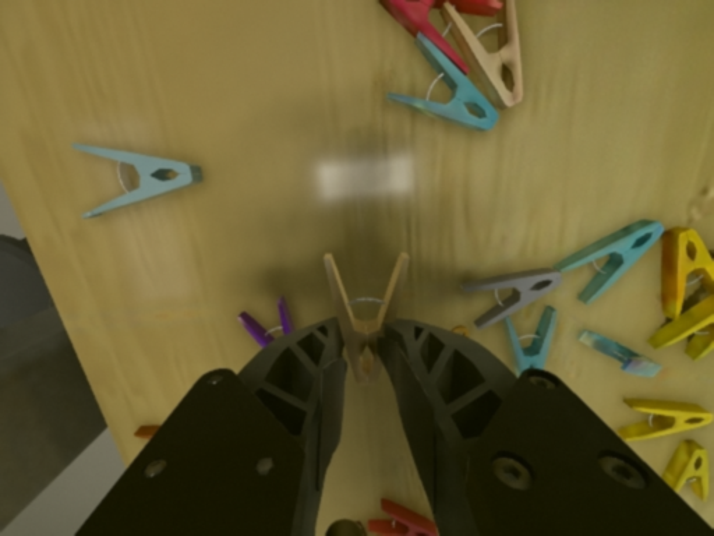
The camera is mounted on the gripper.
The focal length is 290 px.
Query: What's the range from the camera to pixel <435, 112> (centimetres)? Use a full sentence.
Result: Seen from the camera, pixel <435, 112> lies at a depth of 14.3 centimetres.
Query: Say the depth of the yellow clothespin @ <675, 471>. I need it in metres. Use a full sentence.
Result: The yellow clothespin @ <675, 471> sits 0.214 metres from the camera.
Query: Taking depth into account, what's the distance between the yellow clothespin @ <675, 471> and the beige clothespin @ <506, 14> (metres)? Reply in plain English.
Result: Straight-line distance, the yellow clothespin @ <675, 471> to the beige clothespin @ <506, 14>: 0.323 metres.
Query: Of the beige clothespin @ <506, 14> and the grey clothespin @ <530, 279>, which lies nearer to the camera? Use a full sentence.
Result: In the comparison between the beige clothespin @ <506, 14> and the grey clothespin @ <530, 279>, the closer to the camera is the beige clothespin.
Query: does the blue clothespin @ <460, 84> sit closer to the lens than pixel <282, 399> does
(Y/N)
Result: N
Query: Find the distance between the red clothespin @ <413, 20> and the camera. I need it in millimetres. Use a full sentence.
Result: The red clothespin @ <413, 20> lies at roughly 132 millimetres from the camera.
